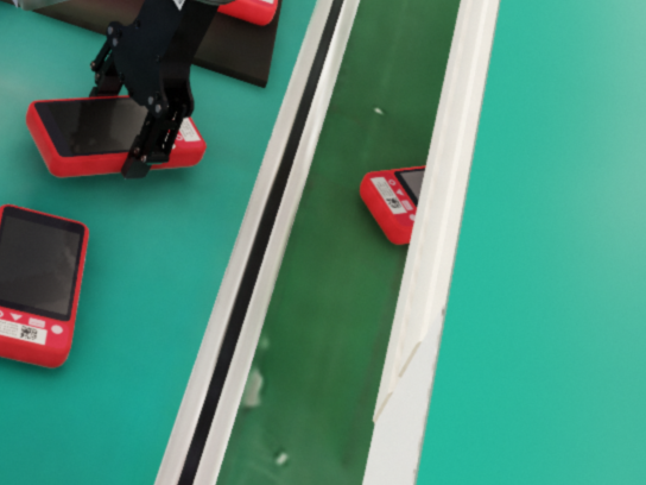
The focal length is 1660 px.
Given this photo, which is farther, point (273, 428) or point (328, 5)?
point (328, 5)

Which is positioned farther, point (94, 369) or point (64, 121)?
point (64, 121)

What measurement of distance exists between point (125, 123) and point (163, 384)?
0.214m

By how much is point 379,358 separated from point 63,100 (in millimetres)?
289

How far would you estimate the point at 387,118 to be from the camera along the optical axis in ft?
4.418

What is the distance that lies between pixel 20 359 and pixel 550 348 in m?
0.631

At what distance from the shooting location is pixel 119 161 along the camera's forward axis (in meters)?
1.162

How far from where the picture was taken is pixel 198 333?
1114mm

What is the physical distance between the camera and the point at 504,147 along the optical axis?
520mm

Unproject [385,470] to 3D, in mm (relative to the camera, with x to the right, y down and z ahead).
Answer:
(17, 62, 452)

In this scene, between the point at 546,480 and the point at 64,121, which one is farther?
the point at 64,121

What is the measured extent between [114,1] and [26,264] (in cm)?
32.5

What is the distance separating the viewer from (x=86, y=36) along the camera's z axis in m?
1.295

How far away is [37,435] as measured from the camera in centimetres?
100.9

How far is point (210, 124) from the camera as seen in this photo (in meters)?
1.272

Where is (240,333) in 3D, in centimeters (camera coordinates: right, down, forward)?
(-5.6, 6.1, 111.7)

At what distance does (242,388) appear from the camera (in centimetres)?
108.3

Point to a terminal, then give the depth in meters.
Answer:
[25, 284], 1.062 meters
